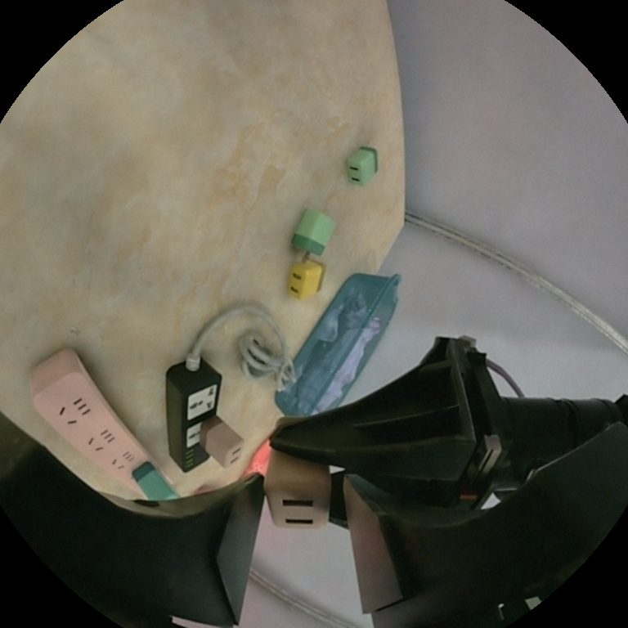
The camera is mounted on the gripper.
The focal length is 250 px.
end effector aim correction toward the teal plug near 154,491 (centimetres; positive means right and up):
(-14.0, -10.0)
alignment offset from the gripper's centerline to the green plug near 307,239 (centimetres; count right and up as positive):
(-0.2, 9.8)
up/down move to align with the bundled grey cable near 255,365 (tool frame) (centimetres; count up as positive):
-3.1
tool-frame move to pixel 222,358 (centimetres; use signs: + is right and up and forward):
(-10.0, -2.9, 16.8)
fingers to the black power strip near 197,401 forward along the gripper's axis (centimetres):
10.3
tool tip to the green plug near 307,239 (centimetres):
22.4
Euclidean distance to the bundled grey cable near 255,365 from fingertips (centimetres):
17.3
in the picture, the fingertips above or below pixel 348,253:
below
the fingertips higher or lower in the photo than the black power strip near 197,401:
lower
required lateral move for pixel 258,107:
left
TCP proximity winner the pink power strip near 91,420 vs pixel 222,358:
pink power strip near 91,420
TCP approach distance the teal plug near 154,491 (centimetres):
2.5
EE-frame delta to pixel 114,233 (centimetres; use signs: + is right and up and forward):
(-11.9, 11.4, 5.1)
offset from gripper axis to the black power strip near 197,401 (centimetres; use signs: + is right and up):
(-10.6, -4.3)
